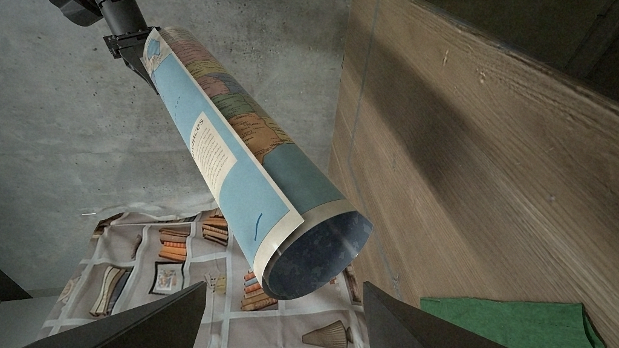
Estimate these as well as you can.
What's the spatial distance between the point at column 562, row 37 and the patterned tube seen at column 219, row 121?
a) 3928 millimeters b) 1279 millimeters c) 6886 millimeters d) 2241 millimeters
b
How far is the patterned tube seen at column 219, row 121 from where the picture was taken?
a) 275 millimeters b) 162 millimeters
a
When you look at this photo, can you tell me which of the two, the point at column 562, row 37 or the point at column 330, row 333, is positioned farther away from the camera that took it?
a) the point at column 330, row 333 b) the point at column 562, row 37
b
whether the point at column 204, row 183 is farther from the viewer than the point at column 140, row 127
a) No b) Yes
b
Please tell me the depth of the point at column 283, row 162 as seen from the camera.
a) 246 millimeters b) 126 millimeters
a
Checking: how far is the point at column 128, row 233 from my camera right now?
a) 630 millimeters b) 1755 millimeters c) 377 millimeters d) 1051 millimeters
d
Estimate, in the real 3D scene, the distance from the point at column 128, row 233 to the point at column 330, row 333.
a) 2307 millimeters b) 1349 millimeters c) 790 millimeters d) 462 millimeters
c
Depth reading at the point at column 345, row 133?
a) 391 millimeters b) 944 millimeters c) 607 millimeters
b
